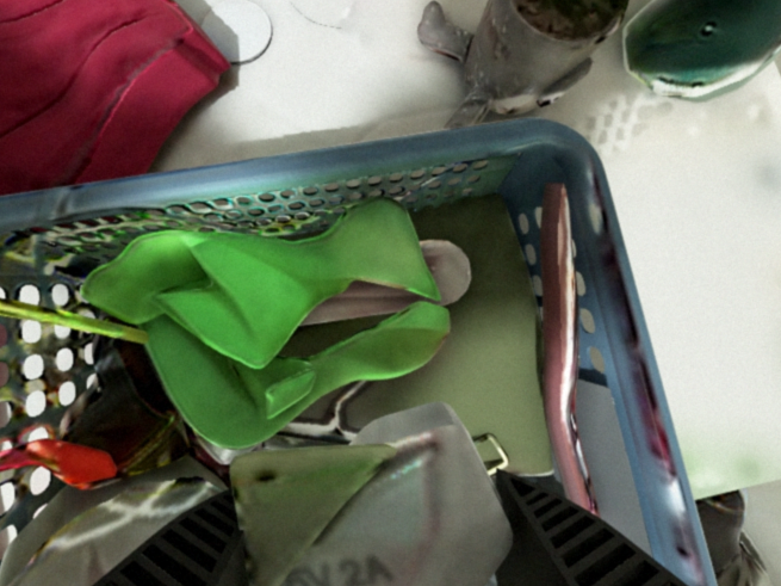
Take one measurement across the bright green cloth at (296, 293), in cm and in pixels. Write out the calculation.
True span: about 13.1 cm
Edge pixels: (149, 363), (417, 236)
Apparent span = sqrt((417 - 149)^2 + (363 - 236)^2) = 297 px
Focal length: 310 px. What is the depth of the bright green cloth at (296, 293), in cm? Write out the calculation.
Depth = focal length * true span / apparent span = 310 * 13.1 / 297 = 13.7 cm
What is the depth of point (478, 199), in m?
0.181
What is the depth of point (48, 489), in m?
0.146
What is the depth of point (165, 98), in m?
0.188
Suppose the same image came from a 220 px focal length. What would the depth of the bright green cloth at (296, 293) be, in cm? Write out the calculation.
Depth = focal length * true span / apparent span = 220 * 13.1 / 297 = 9.7 cm
